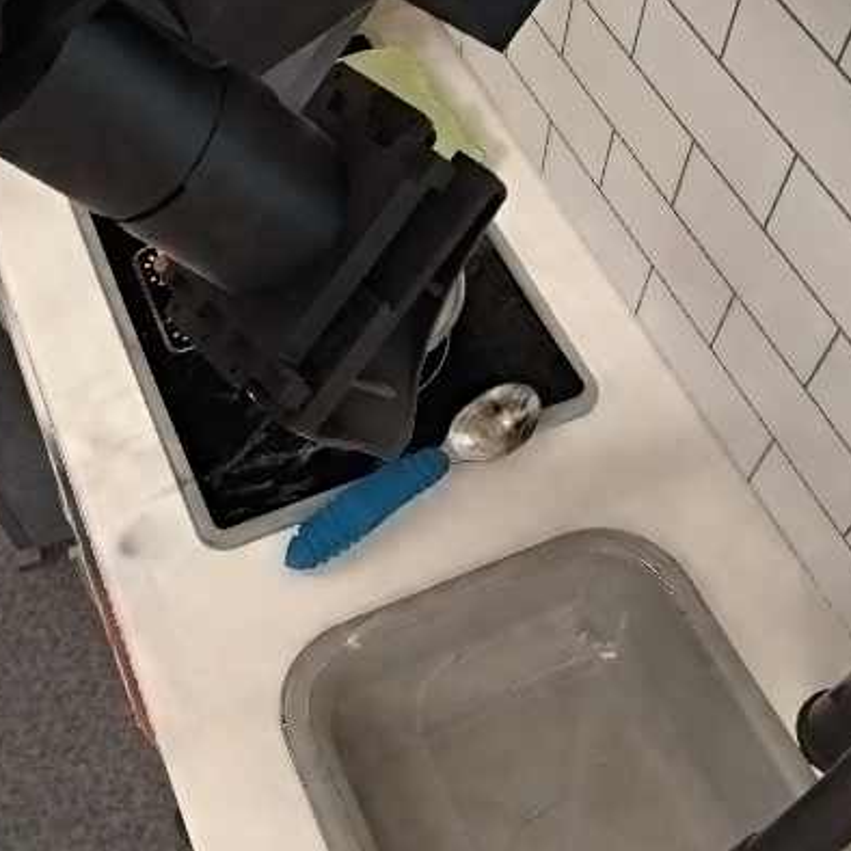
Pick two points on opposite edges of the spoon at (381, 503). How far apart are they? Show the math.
True span ≈ 13.3 cm
Opposite edges: (290, 567), (539, 394)
Span in pixels = √((539 - 290)² + (567 - 394)²) = 303 px
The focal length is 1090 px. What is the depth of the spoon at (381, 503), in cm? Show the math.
Depth = focal length · true span / span in pixels = 1090 · 13.3 / 303 = 47.8 cm
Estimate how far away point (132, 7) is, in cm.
24.1
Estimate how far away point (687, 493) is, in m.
0.467
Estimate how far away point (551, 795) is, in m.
0.475
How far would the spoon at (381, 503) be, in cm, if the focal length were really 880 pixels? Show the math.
Depth = focal length · true span / span in pixels = 880 · 13.3 / 303 = 38.6 cm
